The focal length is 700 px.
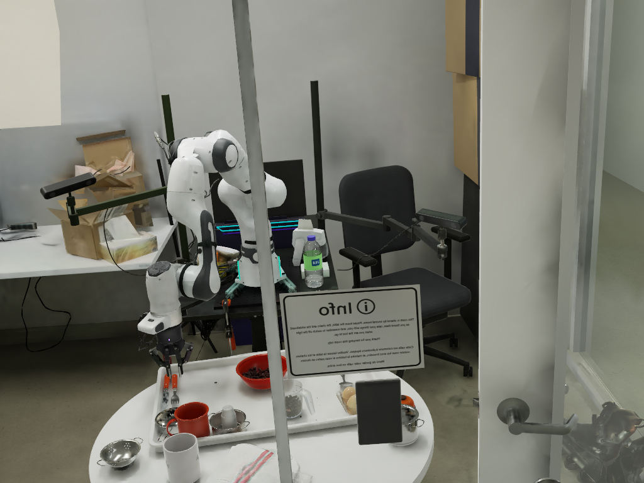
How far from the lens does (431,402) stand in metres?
3.290

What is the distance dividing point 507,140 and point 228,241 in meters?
1.852

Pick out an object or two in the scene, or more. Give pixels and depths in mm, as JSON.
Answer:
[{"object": "white mug", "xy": [178, 470], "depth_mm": 1671}, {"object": "water bottle", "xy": [314, 258], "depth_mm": 2505}, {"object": "steel pot", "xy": [409, 432], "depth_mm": 1775}, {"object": "red mug", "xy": [185, 417], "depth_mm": 1885}, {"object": "red bowl", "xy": [252, 362], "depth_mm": 2169}, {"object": "steel colander", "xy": [122, 461], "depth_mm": 1732}]

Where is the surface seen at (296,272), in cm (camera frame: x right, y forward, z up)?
(-9.8, 268.8, -11.9)

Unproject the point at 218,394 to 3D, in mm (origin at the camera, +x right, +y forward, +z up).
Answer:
(-307, 2080, -452)

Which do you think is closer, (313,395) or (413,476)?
(413,476)

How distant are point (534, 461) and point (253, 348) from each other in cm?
127.1

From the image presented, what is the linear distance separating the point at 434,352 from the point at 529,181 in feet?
7.563

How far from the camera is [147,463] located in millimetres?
1783

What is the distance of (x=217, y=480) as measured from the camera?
1.600 meters

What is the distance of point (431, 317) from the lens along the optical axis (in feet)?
10.830

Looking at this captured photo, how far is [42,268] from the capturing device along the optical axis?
10.688ft

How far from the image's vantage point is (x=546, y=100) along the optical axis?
1228 millimetres

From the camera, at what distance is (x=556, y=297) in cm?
134.3

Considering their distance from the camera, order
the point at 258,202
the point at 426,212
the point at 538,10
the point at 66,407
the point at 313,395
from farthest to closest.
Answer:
the point at 66,407, the point at 426,212, the point at 313,395, the point at 538,10, the point at 258,202

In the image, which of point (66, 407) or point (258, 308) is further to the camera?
point (66, 407)

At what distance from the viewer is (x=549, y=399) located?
1416 mm

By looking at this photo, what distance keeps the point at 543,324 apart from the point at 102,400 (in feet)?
8.853
